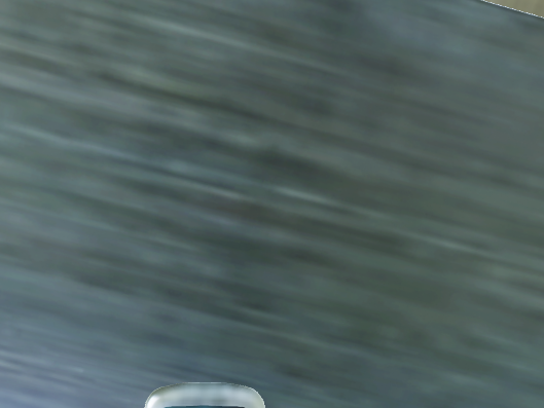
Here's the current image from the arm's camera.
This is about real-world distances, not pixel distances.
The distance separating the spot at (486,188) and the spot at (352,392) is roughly eighty-nine millimetres.
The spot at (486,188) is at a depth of two hundred fifteen millimetres.
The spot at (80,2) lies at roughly one hundred eighty-six millimetres from the camera.
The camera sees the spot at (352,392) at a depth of two hundred thirty-one millimetres.
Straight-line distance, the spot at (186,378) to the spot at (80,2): one hundred thirty-eight millimetres.
